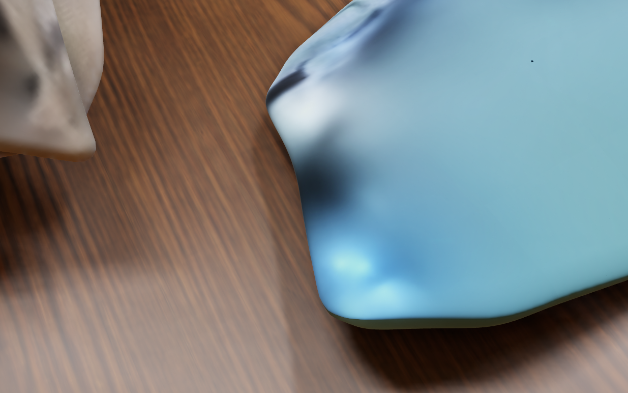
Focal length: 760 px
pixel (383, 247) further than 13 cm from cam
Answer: yes
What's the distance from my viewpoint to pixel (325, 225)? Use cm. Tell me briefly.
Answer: The range from the camera to pixel (325, 225) is 27.2 cm.
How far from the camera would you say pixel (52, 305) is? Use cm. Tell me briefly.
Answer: The range from the camera to pixel (52, 305) is 30.1 cm.
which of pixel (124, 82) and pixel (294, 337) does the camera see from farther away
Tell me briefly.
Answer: As for pixel (124, 82) and pixel (294, 337), the farther away is pixel (124, 82).
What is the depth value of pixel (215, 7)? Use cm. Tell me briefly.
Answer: From the viewpoint of this photo, pixel (215, 7) is 38.1 cm away.
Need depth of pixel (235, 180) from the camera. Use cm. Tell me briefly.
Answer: Pixel (235, 180) sits 32.4 cm from the camera.
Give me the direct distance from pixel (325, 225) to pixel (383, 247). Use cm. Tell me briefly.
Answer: The vector from pixel (325, 225) to pixel (383, 247) has a length of 2.5 cm.
